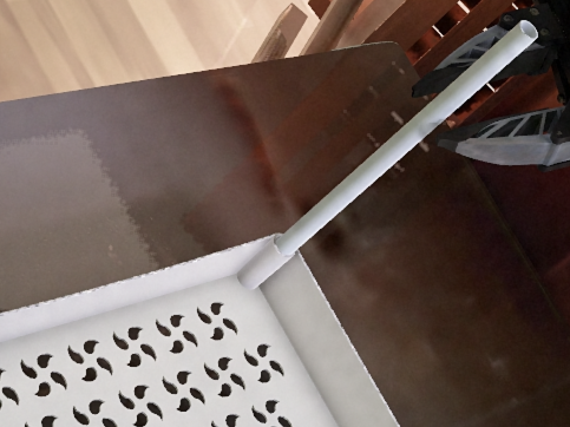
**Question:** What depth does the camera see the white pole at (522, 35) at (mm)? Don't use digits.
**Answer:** nine hundred eighty-two millimetres

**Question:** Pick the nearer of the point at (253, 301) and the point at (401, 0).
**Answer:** the point at (253, 301)

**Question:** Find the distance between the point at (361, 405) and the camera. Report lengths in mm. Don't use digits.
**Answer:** one thousand one hundred twenty-five millimetres

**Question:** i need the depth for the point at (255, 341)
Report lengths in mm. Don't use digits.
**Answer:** one thousand one hundred thirty-eight millimetres

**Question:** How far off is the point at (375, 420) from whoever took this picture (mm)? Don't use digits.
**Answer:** one thousand one hundred twenty millimetres

